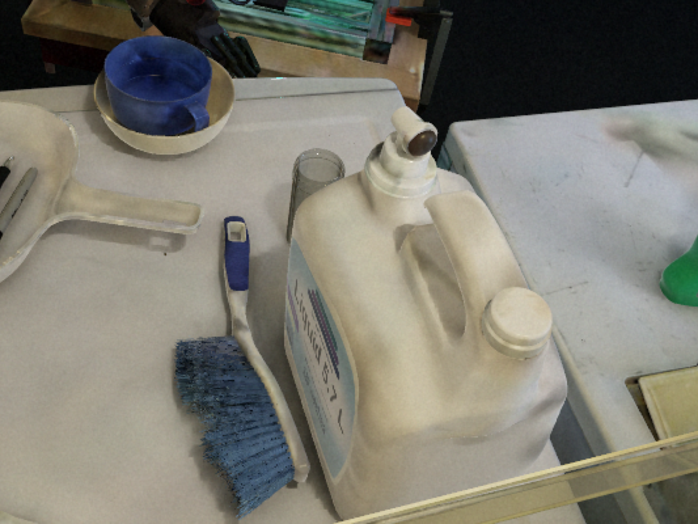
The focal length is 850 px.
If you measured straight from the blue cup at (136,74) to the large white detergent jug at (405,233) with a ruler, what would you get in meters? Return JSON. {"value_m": 0.448}
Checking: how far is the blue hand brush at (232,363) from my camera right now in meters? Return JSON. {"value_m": 0.696}
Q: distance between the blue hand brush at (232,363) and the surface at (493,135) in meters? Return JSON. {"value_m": 0.542}
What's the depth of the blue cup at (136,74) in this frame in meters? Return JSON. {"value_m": 0.906}
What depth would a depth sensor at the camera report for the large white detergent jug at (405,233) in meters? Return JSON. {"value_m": 0.596}
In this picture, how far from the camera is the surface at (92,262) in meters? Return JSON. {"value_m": 0.784}
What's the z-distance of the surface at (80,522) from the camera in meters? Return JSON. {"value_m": 0.633}
